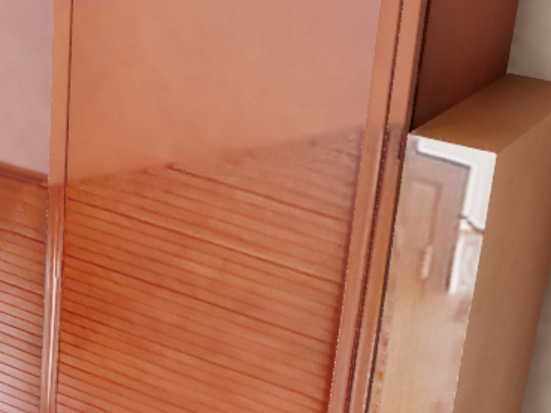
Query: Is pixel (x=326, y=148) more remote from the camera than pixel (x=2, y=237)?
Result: No
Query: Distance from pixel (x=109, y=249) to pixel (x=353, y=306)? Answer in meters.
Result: 0.57 metres
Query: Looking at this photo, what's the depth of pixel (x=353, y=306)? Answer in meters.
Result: 2.49 metres
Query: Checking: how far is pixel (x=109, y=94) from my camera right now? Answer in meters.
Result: 2.63 metres
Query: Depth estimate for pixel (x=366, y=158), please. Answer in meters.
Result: 2.39 metres
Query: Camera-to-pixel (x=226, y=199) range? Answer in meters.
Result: 2.57 metres
